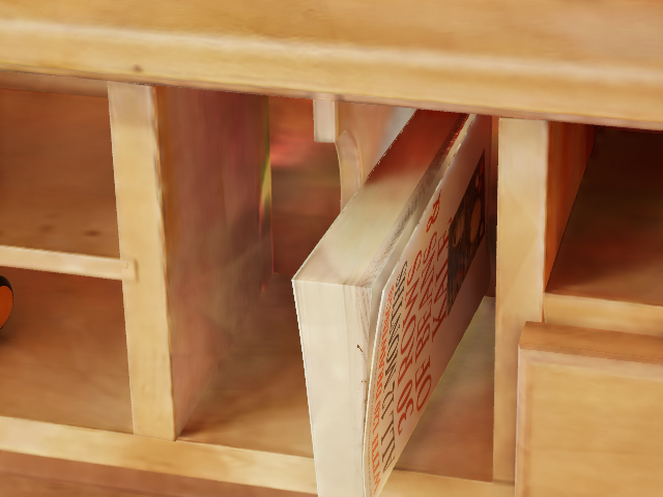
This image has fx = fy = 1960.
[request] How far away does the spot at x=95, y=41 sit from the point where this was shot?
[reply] About 63.1 cm
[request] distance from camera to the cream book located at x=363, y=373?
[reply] About 69.8 cm
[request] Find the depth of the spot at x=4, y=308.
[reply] About 84.7 cm
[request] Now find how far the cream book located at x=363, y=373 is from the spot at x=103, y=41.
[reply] About 15.5 cm
